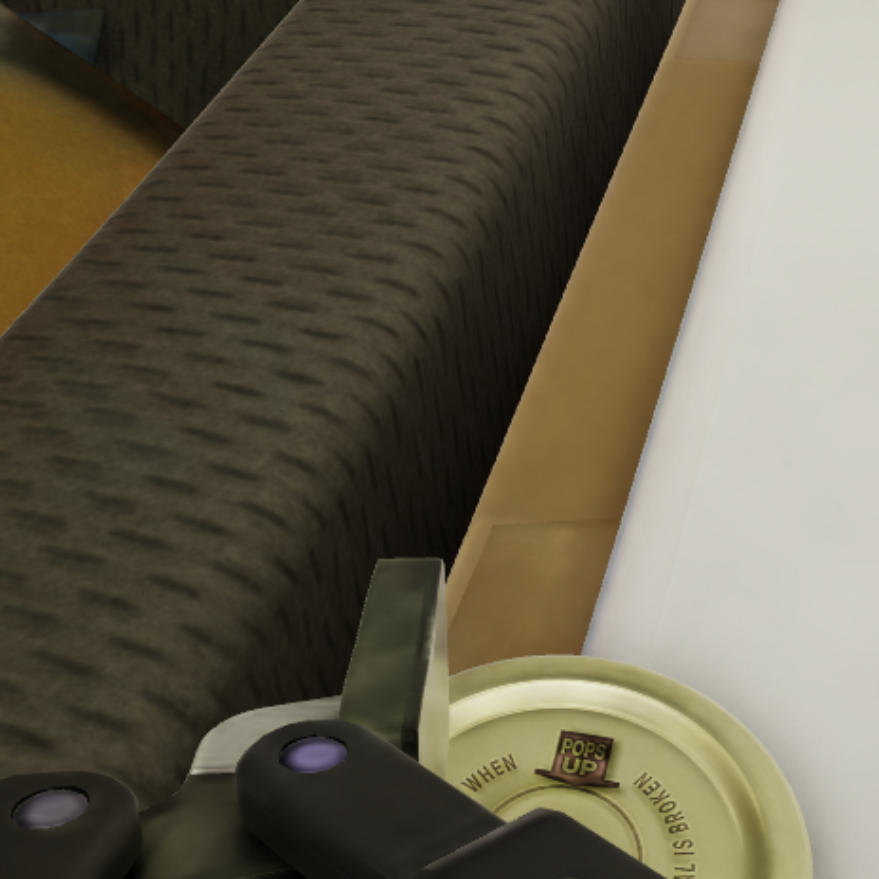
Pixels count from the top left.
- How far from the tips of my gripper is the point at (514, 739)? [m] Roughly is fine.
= 0.05
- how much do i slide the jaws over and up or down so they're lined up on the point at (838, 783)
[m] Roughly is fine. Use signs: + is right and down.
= 0.01, 0.04
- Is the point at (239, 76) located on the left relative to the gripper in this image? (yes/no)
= Yes
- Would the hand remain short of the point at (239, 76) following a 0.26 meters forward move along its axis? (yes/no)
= Yes
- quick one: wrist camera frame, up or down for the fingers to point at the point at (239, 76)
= up
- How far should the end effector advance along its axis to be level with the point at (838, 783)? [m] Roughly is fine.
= 0.02
